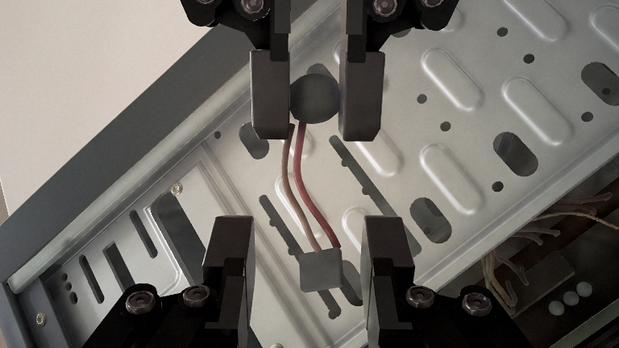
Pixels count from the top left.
> When you look at this photo, can you tell me which of the two, the spot at x=436, y=77 or the small dark speaker located at x=324, y=93, is positioned farther away from the camera that took it?
The spot at x=436, y=77
> Depth of the spot at x=180, y=347 from the viewer, in cm? A rough figure will do.
About 10 cm
> Give me the range from the camera to the spot at x=575, y=286. In cm, please. A rough figure will do.
About 33 cm
> How far apart, point to point, are the small dark speaker located at x=324, y=93 and the spot at x=314, y=332, in cm? A rough figure will do.
About 11 cm
> Find the distance between the spot at x=314, y=332 and the camera. In cm, please. A rough figure will do.
About 22 cm
> Between the spot at x=120, y=260 and the spot at x=491, y=226, which is nearer the lens?
The spot at x=491, y=226
> Not the pixel distance, the real one: how far is the spot at x=491, y=226 from the spot at x=120, y=260, in cm? A rough figure will do.
About 19 cm
> Where along the depth axis is the spot at x=449, y=227, counting from the camera, in cm? A rough figure will do.
About 32 cm
